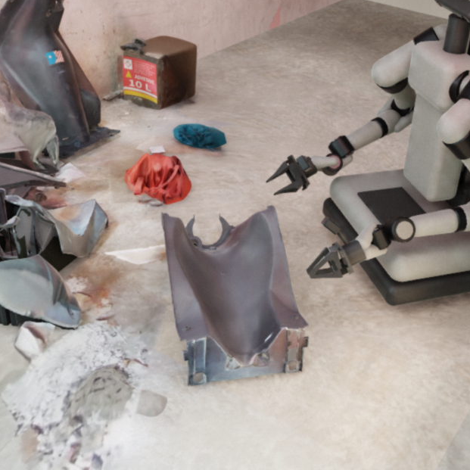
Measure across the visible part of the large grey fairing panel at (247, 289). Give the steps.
Real size ≈ 30.6 cm
Endpoints: (171, 300), (291, 284)
Apparent size = √((291 − 171)² + (300 − 284)²) = 121 px
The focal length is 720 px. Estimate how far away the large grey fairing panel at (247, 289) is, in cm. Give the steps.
Depth = focal length × real size / apparent size = 720 × 30.6 / 121 = 182.1 cm
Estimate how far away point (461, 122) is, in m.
1.706
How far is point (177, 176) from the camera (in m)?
2.375
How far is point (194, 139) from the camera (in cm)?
271.5
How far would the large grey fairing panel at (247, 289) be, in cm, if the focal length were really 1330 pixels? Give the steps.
Depth = focal length × real size / apparent size = 1330 × 30.6 / 121 = 336.3 cm
